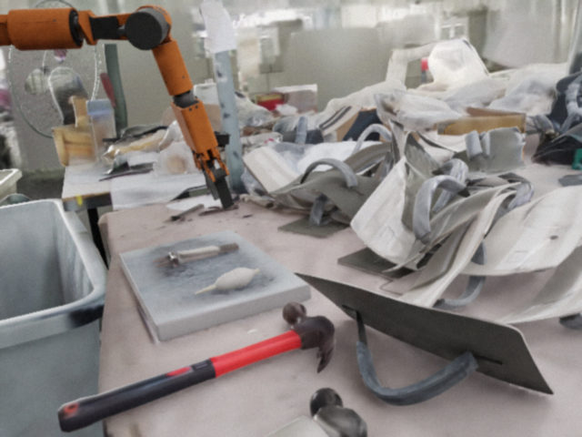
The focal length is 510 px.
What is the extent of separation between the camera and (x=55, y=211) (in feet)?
5.531

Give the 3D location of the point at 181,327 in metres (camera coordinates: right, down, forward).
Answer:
(-0.128, 0.127, 0.600)

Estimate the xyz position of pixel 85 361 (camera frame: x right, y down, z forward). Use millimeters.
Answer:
(-406, 284, 1018)

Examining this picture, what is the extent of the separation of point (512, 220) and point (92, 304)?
0.738 metres

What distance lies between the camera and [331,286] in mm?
511

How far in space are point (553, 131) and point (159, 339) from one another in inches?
45.85

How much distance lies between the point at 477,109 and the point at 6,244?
4.934 ft

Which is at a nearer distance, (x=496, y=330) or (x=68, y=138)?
(x=496, y=330)

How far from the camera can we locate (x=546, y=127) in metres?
1.337

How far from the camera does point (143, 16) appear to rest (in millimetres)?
733

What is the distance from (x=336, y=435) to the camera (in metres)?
0.387

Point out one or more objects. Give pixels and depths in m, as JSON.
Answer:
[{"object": "tan open container", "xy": [83, 147], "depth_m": 1.653}]

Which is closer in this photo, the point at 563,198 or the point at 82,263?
the point at 563,198

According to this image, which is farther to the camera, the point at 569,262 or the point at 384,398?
the point at 569,262

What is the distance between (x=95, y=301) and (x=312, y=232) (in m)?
0.429

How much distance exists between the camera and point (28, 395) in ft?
3.209

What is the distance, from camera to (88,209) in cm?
191.3

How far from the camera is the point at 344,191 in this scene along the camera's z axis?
3.144 feet
